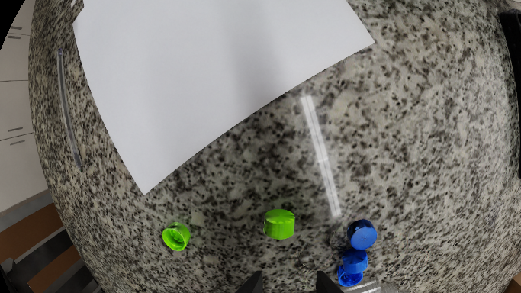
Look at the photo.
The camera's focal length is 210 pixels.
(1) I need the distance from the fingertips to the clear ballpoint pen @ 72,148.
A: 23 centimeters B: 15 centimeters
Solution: A
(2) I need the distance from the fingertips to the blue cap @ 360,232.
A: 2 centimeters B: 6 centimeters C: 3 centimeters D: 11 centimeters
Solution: B
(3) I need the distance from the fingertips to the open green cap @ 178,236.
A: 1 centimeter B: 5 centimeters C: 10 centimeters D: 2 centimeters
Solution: C
